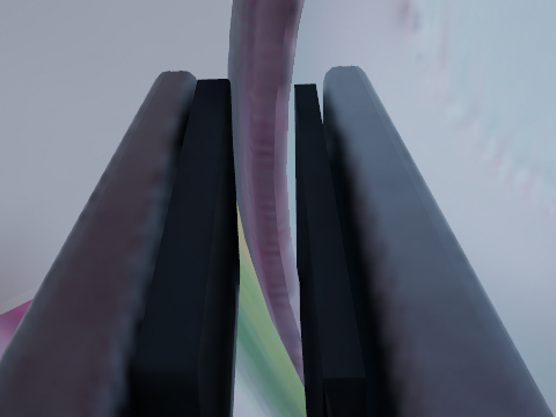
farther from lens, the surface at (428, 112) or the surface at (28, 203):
the surface at (28, 203)
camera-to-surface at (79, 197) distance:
17.5 centimetres
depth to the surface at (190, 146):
6.1 centimetres
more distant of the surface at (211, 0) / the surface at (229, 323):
the surface at (211, 0)
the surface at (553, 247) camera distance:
14.3 centimetres
